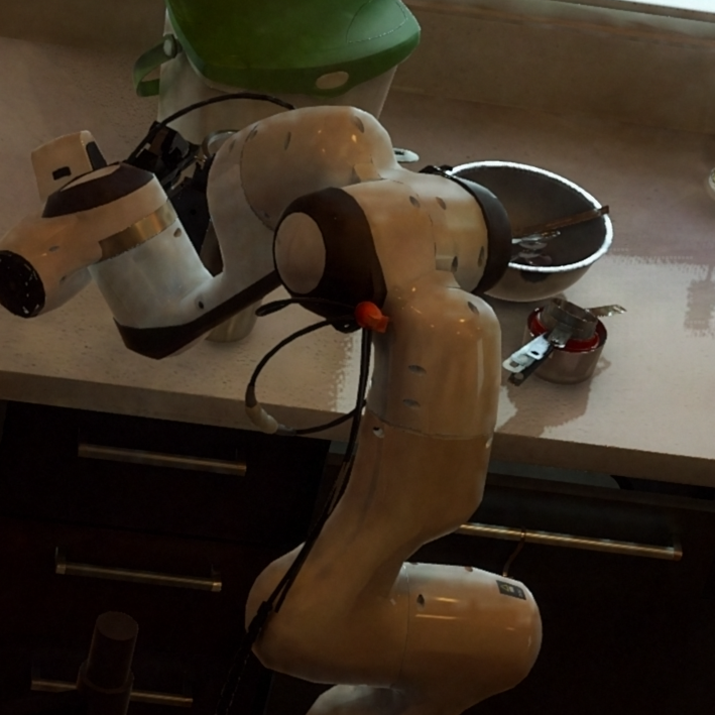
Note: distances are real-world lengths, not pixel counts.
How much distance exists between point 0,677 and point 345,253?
1085 millimetres

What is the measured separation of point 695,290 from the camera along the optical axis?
4.422 meters

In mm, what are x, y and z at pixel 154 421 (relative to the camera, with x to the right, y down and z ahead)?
(-204, 64, 4129)

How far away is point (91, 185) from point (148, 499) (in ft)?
1.756

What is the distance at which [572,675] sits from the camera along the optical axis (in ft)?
14.075

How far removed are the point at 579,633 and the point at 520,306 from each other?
0.353 m

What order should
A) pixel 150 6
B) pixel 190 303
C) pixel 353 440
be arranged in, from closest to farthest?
pixel 353 440 < pixel 190 303 < pixel 150 6

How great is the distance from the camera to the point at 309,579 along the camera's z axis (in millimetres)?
3455

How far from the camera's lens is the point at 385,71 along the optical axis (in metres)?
4.289

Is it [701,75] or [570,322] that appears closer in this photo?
[570,322]

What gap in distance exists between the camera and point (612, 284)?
14.433 feet

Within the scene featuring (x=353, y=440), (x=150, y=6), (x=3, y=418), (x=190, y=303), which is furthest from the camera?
(x=150, y=6)

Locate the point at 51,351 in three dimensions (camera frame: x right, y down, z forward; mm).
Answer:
(-305, -6, 4101)

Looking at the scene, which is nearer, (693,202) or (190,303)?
(190,303)

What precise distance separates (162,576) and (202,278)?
1.752 feet

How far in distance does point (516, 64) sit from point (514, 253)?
30.6 centimetres

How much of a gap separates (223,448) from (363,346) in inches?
31.01

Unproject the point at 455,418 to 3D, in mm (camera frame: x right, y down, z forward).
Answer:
(81, 50, 3403)

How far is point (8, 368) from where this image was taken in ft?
13.330

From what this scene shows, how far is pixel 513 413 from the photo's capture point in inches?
164.22

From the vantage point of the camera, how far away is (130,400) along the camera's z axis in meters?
4.090

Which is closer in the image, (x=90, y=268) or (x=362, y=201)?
(x=362, y=201)

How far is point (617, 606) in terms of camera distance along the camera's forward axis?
4.239 metres
